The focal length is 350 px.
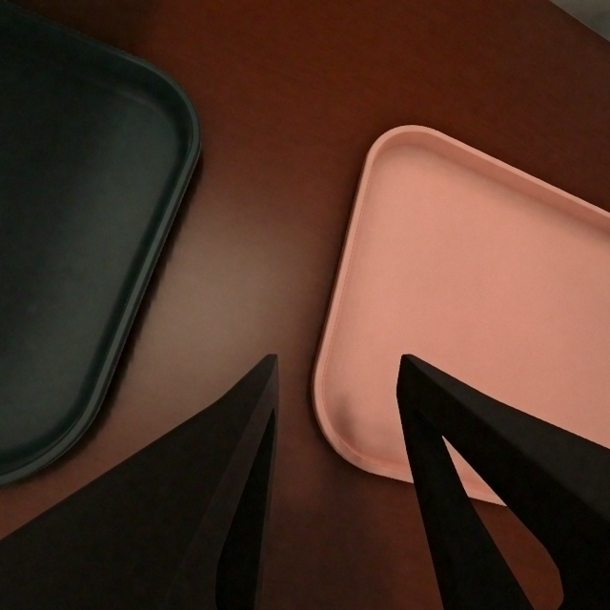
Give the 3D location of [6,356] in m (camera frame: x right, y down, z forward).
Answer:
(-0.105, 0.018, 0.124)

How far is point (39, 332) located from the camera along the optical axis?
0.128 m

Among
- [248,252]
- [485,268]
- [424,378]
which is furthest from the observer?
[485,268]

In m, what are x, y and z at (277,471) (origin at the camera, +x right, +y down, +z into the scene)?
(-0.011, 0.067, 0.142)

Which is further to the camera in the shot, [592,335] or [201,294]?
[592,335]

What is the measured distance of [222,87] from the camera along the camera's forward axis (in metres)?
0.172

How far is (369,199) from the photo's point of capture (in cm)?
17.8

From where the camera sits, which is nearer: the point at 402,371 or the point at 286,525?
the point at 402,371

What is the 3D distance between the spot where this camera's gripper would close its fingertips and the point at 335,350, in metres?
0.057

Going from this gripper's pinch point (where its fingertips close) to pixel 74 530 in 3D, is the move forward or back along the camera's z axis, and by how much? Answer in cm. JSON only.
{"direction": "back", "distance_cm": 6.7}

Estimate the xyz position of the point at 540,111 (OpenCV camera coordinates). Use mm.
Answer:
(155, -128, 232)

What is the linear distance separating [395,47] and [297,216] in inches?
5.15

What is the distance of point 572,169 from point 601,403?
0.147 metres

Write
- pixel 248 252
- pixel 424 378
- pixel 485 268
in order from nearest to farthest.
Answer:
1. pixel 424 378
2. pixel 248 252
3. pixel 485 268

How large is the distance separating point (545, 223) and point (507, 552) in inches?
6.90

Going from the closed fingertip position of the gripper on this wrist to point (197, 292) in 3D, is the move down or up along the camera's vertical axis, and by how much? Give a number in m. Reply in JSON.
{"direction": "up", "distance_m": 0.025}

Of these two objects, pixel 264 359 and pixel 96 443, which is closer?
pixel 264 359

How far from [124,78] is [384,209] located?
0.132m

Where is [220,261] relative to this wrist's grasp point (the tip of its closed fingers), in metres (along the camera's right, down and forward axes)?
(-0.046, -0.038, 0.054)

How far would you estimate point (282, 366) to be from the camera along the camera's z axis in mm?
152

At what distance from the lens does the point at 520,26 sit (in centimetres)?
24.5

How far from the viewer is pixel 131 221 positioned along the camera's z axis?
145 millimetres

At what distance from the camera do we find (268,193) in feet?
0.548

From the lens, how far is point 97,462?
127 mm

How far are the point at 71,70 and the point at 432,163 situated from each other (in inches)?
6.96

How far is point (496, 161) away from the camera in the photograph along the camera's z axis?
18.9cm

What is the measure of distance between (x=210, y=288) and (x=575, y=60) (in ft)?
1.008
